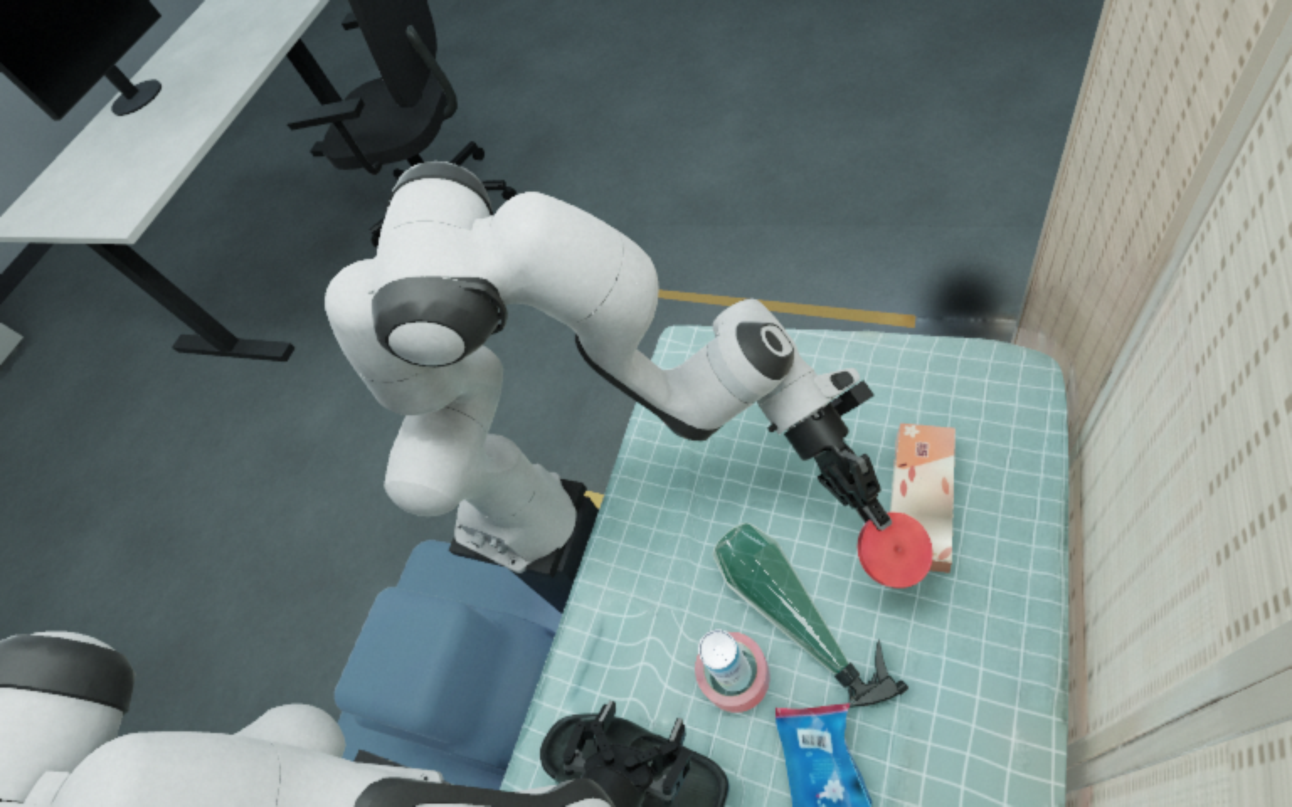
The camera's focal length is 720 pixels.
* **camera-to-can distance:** 923 mm
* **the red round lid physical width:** 100 mm
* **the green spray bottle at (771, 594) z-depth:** 1017 mm
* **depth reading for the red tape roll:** 1017 mm
